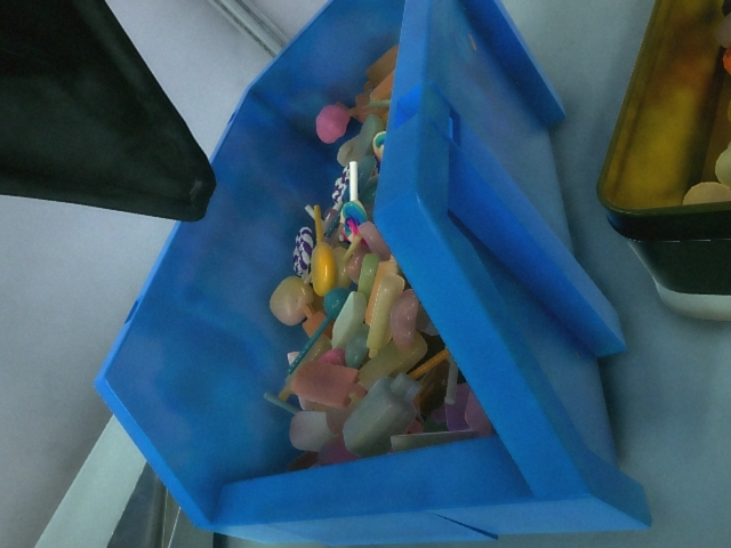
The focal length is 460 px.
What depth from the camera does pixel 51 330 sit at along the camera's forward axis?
52.3cm

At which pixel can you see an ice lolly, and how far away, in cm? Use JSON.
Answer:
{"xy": [385, 449], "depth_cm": 14.7}

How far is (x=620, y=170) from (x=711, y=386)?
68mm

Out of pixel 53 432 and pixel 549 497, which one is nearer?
pixel 549 497

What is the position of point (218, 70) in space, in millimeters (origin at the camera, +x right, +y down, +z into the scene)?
(-203, -282, 648)

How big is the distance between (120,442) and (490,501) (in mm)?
454

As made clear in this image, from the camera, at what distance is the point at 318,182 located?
293 mm

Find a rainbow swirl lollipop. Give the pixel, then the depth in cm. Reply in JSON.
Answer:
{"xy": [350, 210], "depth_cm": 20.3}

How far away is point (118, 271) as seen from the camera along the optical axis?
1.854 feet

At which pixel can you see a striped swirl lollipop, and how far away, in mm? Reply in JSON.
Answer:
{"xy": [299, 262], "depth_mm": 235}

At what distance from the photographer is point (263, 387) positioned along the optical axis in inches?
8.21

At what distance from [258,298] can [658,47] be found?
188 mm

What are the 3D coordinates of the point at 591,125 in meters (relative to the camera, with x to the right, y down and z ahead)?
(0.109, -0.072, 0.221)

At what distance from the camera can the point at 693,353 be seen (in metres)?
0.139

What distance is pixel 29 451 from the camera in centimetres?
50.8

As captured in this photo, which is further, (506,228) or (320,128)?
(320,128)

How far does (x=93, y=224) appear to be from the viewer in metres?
0.551

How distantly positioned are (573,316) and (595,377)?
2.4 cm

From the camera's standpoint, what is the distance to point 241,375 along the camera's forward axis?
0.203 meters

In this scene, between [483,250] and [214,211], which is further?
[214,211]
